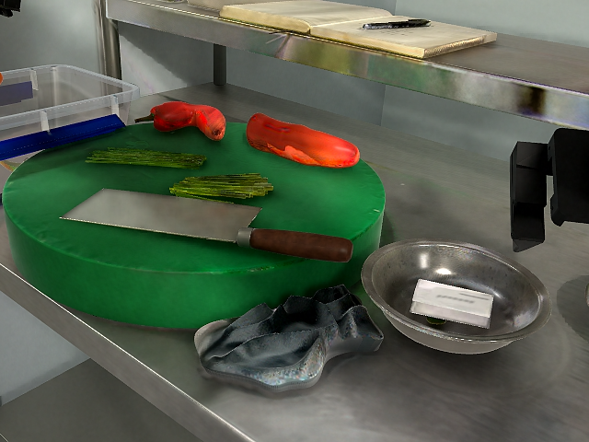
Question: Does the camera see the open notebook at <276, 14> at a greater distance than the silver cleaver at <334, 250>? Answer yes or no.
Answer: yes

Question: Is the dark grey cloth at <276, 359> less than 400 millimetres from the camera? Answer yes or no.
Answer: no

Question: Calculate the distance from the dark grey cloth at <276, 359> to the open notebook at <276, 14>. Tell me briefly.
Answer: ~573 millimetres

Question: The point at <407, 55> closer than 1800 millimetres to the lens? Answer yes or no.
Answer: yes

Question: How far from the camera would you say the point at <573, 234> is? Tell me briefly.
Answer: Around 844 millimetres.

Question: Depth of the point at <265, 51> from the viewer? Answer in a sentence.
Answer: That's 938 millimetres.

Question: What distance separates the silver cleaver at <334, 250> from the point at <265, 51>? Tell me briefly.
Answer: roughly 475 millimetres

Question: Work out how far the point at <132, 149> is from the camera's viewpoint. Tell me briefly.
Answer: About 825 millimetres from the camera.

